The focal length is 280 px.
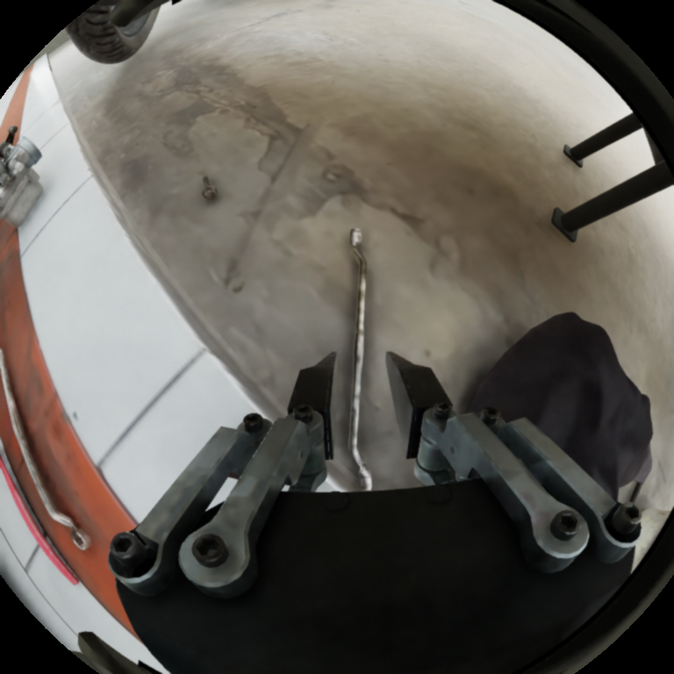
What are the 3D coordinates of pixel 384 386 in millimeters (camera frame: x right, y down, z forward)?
(29, 30, 168)

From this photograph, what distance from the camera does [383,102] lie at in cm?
22.9

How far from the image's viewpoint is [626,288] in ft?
0.651

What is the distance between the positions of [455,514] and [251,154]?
267mm

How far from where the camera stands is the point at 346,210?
19.5 centimetres

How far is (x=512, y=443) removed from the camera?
0.052m

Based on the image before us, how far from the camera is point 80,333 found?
0.406ft

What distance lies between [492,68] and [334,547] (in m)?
0.608

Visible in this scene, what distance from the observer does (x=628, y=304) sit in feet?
0.638

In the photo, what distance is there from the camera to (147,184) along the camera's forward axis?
0.192m

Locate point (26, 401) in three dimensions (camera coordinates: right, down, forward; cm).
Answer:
(-22.0, 4.6, 11.0)

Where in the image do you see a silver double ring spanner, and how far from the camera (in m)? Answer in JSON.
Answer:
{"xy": [354, 414], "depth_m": 0.155}

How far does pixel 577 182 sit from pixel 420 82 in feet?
0.757

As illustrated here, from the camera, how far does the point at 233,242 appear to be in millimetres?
184

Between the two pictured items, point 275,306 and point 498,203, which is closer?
point 275,306

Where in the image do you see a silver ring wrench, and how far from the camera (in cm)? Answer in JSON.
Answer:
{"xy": [87, 540], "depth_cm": 9.3}

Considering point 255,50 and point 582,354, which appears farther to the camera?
point 255,50

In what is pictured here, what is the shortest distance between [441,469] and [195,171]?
269 mm
